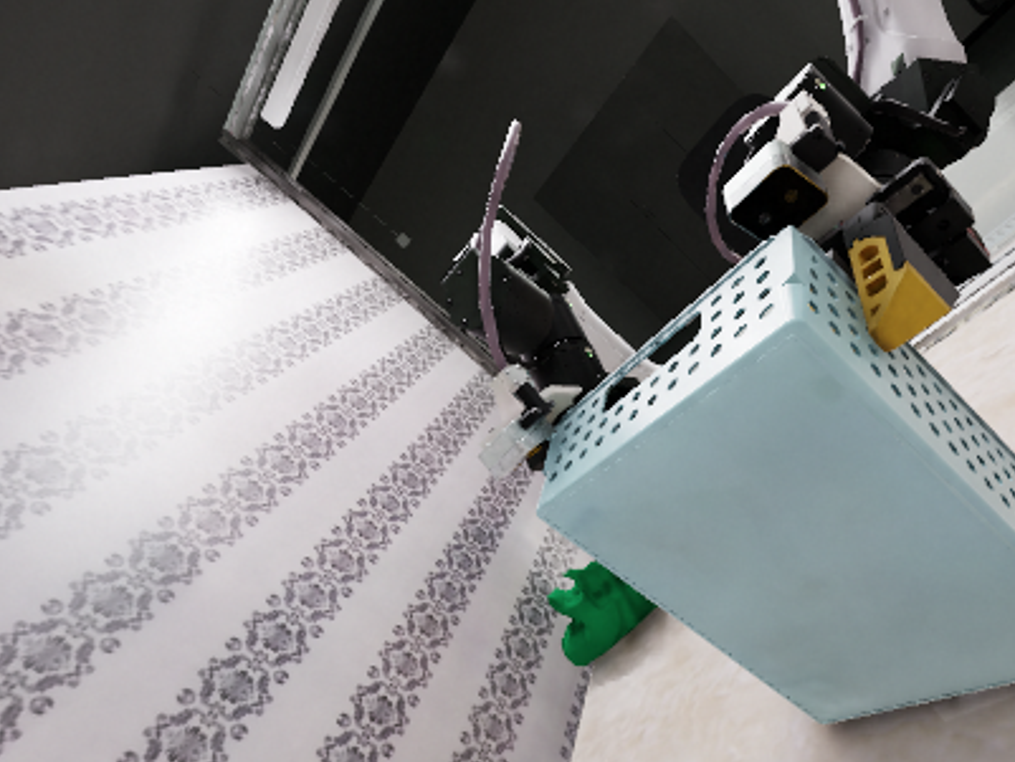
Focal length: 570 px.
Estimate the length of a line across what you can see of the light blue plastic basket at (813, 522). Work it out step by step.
True span ≈ 21.2 cm
Edge pixels: (722, 653), (976, 412)
Apparent span = √((976 - 722)² + (653 - 412)²) = 350 px
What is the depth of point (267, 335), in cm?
83.7
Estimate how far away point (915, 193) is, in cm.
30.6
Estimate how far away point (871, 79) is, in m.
0.42
